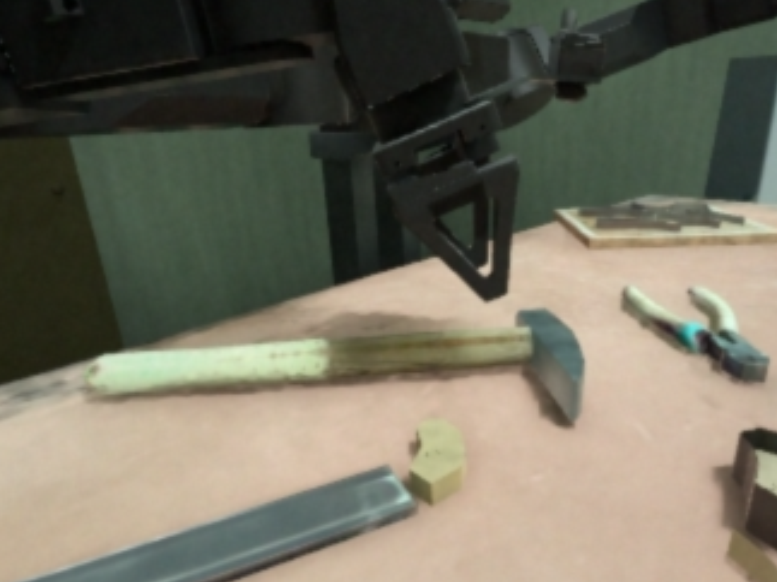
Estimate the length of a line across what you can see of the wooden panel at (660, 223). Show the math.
Real size ≈ 25.4 cm
Endpoints: (563, 227), (757, 221)
Apparent size = √((757 − 563)² + (227 − 221)²) = 194 px
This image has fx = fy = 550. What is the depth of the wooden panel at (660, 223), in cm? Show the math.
Distance = focal length × real size / apparent size = 550 × 25.4 / 194 = 72.0 cm
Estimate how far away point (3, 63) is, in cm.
27.9
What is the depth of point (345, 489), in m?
0.25
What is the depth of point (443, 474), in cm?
24.8
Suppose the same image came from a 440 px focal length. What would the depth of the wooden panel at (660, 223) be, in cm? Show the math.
Distance = focal length × real size / apparent size = 440 × 25.4 / 194 = 57.6 cm
